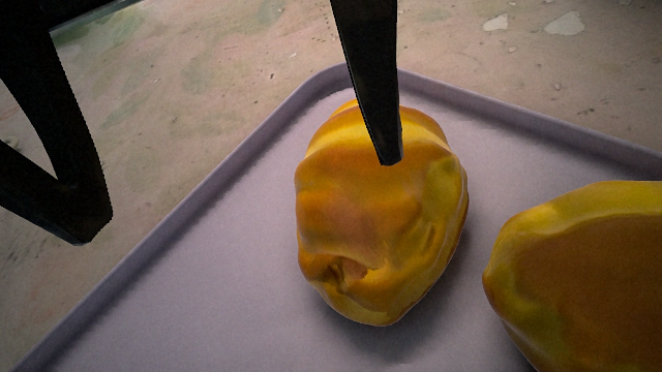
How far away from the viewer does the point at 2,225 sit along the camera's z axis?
0.253 meters

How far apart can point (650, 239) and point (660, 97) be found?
11.5 cm

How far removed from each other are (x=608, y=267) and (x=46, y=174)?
135 millimetres

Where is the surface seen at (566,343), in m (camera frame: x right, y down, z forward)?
(0.061, 0.041, 0.100)

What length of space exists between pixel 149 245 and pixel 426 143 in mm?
142

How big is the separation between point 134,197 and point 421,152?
0.179m

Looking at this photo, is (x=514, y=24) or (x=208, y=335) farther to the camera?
(x=514, y=24)

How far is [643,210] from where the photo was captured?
0.096 metres

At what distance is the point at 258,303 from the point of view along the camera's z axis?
0.545 feet

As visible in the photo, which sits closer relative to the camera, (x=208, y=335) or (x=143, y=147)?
(x=208, y=335)

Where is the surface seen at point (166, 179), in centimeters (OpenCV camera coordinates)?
(-9.9, -0.4, 23.2)

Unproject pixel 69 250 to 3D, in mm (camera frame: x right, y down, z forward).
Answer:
(-151, 37, 223)

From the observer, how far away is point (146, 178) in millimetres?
238

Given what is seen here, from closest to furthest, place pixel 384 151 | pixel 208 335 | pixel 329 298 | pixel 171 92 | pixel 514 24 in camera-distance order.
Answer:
1. pixel 384 151
2. pixel 329 298
3. pixel 208 335
4. pixel 514 24
5. pixel 171 92

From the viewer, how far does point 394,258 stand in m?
0.129

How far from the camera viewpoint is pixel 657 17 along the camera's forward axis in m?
0.193

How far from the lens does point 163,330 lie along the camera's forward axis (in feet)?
0.565

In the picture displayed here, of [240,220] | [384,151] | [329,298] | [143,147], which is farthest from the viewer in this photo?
[143,147]

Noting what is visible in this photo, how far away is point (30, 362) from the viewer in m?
0.173

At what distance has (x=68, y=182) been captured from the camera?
3.93 inches

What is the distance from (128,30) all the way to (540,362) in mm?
405

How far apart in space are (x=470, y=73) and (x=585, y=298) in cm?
14.4
